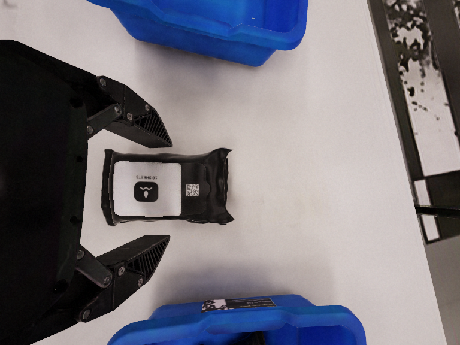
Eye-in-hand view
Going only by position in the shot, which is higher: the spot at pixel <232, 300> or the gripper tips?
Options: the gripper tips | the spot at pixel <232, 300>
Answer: the gripper tips
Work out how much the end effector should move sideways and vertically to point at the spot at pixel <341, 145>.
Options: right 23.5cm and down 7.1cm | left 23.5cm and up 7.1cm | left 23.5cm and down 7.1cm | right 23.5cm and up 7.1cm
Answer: right 23.5cm and up 7.1cm
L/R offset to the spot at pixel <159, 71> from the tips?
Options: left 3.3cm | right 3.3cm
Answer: left 3.3cm
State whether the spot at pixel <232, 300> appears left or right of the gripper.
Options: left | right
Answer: right
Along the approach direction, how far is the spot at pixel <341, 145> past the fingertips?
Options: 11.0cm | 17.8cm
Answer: 11.0cm
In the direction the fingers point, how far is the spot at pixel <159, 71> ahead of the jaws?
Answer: 2.8cm
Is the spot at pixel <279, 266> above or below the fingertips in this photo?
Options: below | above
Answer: below
